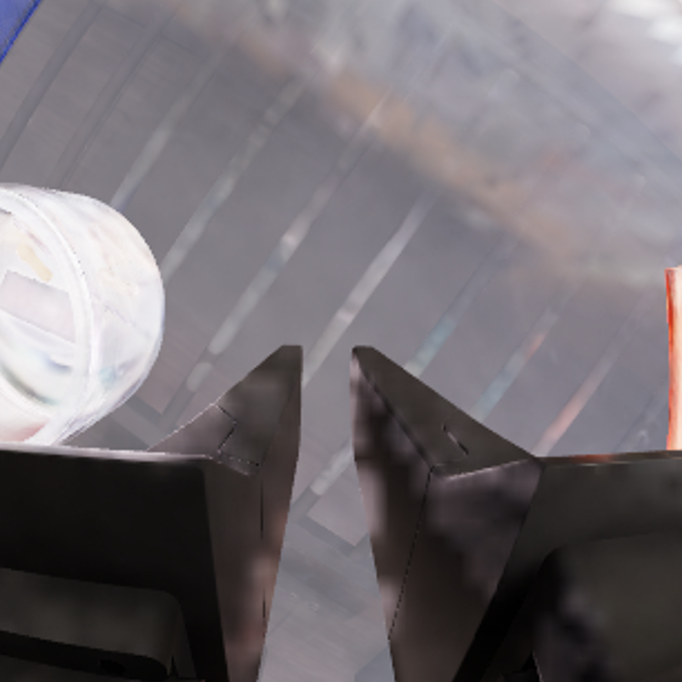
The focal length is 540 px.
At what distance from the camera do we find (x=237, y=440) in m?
0.066

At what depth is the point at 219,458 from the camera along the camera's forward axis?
0.200 feet

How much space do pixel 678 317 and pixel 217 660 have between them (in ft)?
0.544

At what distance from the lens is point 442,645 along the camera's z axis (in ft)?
0.185

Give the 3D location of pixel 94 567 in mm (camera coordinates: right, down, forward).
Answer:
(-21, 20, 41)

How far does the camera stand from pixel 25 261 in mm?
151

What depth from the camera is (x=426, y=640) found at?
0.062 metres

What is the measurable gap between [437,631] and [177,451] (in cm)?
3.8

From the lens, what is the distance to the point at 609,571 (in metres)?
0.040

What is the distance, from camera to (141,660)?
0.120ft

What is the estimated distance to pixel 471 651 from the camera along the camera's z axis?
50mm

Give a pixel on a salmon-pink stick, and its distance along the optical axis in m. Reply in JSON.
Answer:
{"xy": [680, 306], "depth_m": 0.152}

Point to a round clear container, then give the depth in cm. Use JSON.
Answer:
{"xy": [25, 357], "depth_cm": 16.2}

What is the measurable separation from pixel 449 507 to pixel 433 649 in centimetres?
2.0

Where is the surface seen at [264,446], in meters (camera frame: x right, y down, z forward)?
(-0.009, 0.013, 0.065)

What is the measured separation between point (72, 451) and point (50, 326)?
144 mm
